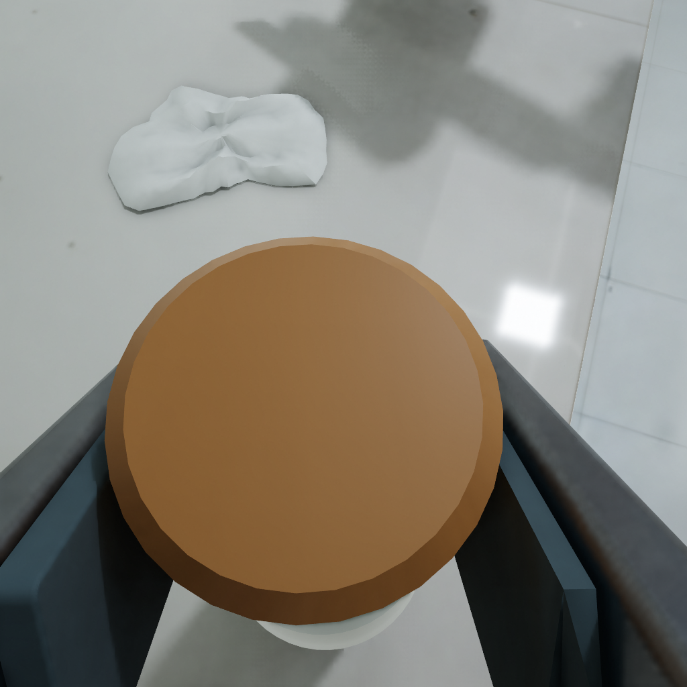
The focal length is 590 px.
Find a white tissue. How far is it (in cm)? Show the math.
Pixel: (292, 141)
Endpoints: (111, 155), (323, 123)
Span in the image = sqrt((323 - 111)**2 + (155 - 123)**2) = 214 px
Physical span ~ 13.8 cm
Distance from the camera = focal length * physical span / span in the image = 590 * 13.8 / 214 = 38.0 cm
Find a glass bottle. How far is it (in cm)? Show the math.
Pixel: (353, 398)
Endpoints: (187, 589), (420, 271)
Span in the image = sqrt((420 - 187)**2 + (589 - 271)**2) = 394 px
Physical span ~ 2.9 cm
Distance from the camera = focal length * physical span / span in the image = 590 * 2.9 / 394 = 4.3 cm
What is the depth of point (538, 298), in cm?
35.4
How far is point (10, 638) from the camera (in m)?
0.04
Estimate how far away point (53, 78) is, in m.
0.41
